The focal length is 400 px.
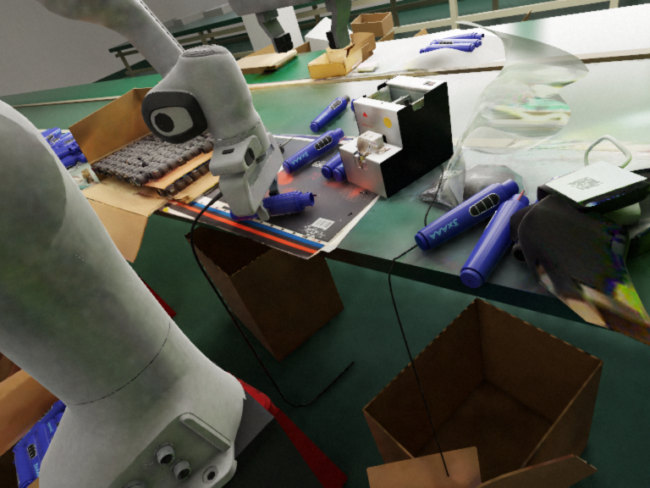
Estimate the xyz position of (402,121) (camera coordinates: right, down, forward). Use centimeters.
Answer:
(13.0, -20.5, 67.2)

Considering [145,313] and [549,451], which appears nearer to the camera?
[145,313]

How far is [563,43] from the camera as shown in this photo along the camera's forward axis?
1082mm

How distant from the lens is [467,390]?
3.717 ft

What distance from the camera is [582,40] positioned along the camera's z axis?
1.061 meters

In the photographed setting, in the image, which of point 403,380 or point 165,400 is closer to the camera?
point 165,400

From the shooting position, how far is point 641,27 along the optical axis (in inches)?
39.91

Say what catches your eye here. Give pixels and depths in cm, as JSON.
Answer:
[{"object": "clear plastic bag", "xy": [523, 91], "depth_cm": 59.5}, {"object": "silver black machine", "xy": [402, 143], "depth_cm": 69.2}, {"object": "blue casing", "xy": [285, 206], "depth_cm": 76.5}]

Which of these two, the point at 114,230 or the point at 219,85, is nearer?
the point at 219,85

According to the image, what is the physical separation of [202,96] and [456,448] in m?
1.026

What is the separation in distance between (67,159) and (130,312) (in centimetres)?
143.5

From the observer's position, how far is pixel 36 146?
21.4 centimetres

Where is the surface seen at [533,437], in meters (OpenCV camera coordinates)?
(0.534, 0.494, 1.017)

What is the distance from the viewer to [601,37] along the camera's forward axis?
1.037 meters

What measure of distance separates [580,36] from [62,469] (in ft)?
4.610

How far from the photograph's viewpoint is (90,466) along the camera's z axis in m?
0.352

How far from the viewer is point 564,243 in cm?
44.4

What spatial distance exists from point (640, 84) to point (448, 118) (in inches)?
17.50
